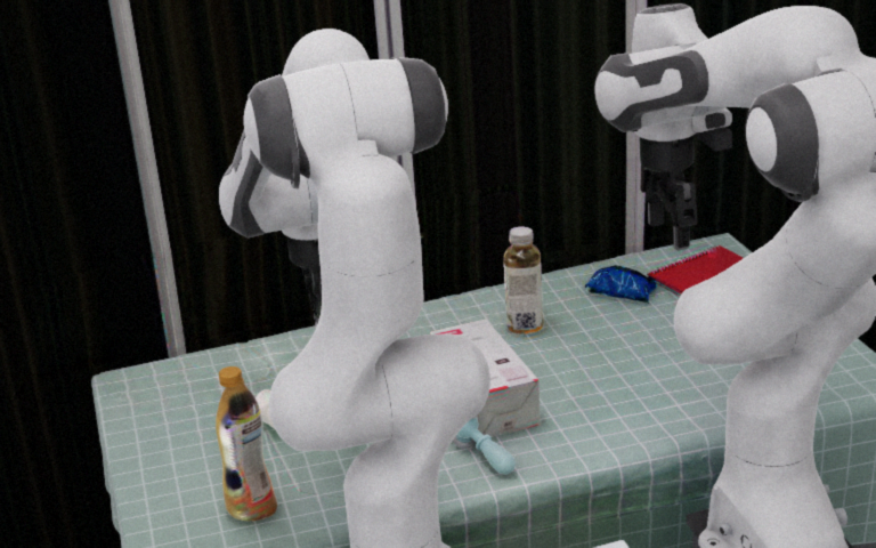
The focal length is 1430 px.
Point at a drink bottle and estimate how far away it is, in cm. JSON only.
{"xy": [524, 283], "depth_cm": 239.6}
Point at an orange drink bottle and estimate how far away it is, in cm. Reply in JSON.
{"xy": [236, 456], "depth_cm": 197.1}
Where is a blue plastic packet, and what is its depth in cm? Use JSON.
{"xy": [624, 276], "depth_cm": 254.4}
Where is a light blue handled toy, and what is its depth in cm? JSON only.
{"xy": [499, 464], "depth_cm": 205.9}
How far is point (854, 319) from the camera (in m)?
1.73
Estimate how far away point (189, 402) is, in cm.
230.8
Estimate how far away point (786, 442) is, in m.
1.78
